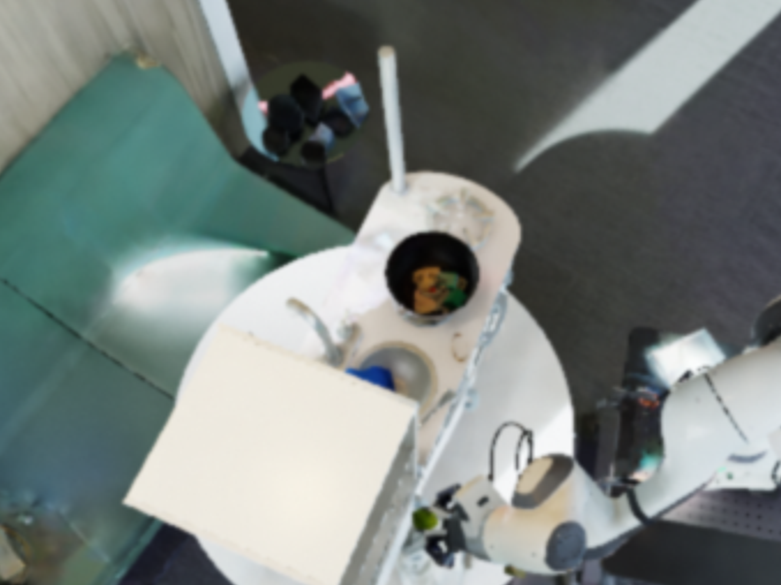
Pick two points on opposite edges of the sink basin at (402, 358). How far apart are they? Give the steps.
True span ≈ 14.9 cm
Edges: (373, 347), (435, 396)
Span in the image = sqrt((435 - 373)^2 + (396 - 347)^2) = 79 px
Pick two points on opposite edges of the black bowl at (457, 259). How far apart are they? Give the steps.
True span ≈ 16.7 cm
Edges: (399, 306), (463, 242)
Span in the image = sqrt((463 - 399)^2 + (306 - 242)^2) = 91 px
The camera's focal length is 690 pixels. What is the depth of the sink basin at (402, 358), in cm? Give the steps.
Distance = focal length * true span / span in the image = 690 * 14.9 / 79 = 130.1 cm
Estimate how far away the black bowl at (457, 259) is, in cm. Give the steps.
Distance = focal length * true span / span in the image = 690 * 16.7 / 91 = 126.6 cm
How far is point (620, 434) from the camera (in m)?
1.596
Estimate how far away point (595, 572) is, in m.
2.212
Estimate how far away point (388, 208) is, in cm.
138.7
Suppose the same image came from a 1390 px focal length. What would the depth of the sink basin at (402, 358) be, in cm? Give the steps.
Distance = focal length * true span / span in the image = 1390 * 14.9 / 79 = 262.2 cm
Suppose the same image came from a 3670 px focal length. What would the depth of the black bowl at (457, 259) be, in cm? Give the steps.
Distance = focal length * true span / span in the image = 3670 * 16.7 / 91 = 673.5 cm
